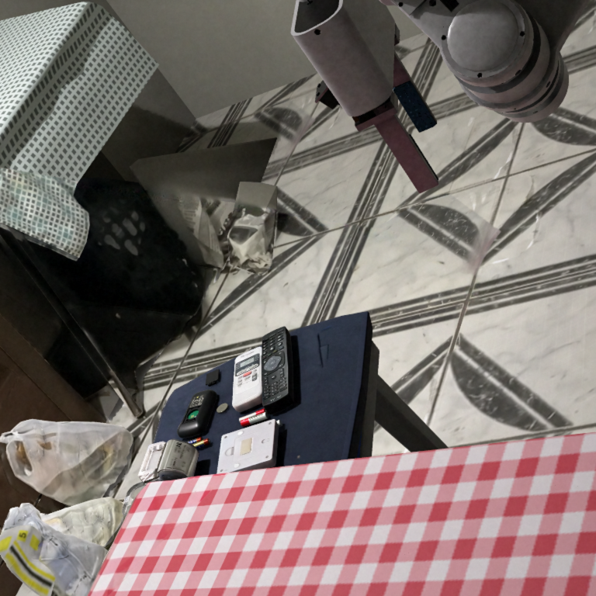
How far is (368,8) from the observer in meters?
1.06

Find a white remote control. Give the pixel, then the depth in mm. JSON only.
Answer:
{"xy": [252, 374], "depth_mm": 1891}

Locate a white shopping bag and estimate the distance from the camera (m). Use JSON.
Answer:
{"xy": [89, 449], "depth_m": 3.025}

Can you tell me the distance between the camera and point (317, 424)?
174.3cm

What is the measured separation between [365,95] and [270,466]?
2.619 ft

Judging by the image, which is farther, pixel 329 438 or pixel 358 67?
pixel 329 438

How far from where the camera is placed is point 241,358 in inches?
76.50

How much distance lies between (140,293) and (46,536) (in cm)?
82.0

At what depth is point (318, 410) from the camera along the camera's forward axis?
1769 mm

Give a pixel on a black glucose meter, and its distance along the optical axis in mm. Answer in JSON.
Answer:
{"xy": [204, 406], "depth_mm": 1893}

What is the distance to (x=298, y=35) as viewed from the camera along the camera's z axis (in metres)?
0.99

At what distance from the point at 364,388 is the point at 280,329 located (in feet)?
0.73

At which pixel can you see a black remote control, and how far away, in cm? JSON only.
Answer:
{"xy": [280, 379], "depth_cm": 183.4}

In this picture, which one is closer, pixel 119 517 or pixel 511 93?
pixel 511 93

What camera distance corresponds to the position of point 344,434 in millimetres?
1692

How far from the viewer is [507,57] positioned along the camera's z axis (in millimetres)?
873

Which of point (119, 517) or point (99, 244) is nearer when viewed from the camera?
point (119, 517)

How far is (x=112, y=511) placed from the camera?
291.9cm

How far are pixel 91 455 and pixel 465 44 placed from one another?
2296 mm

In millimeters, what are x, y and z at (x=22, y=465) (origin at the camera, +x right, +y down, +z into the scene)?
(-641, 390, 2905)

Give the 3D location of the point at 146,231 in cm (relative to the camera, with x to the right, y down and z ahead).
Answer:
(-41.2, -18.0, 338.6)
